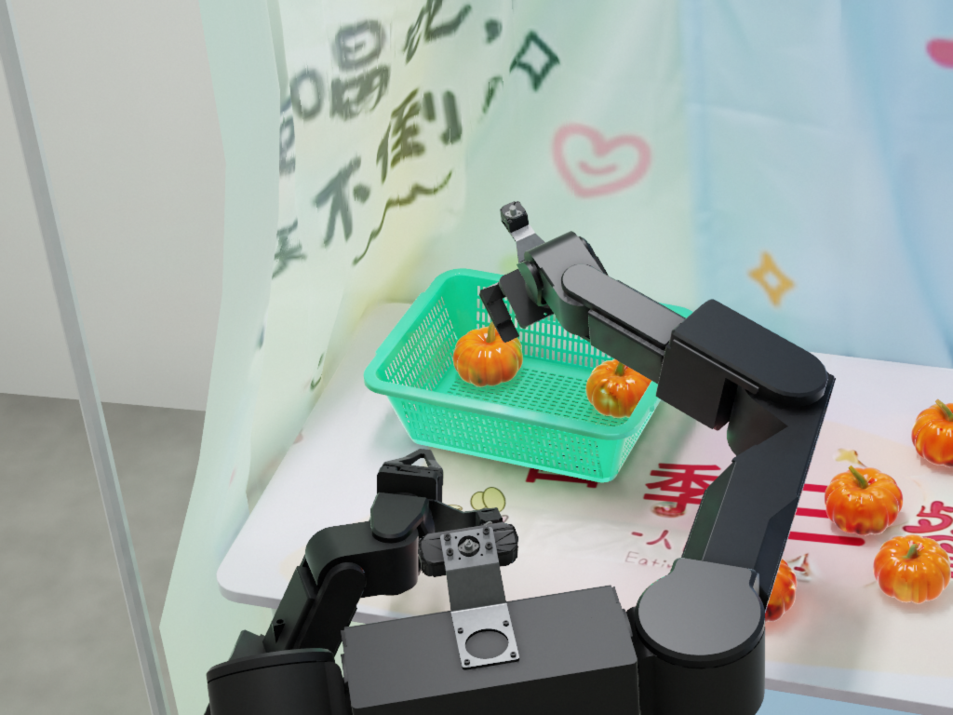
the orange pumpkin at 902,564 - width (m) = 0.08
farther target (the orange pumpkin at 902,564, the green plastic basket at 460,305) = green plastic basket
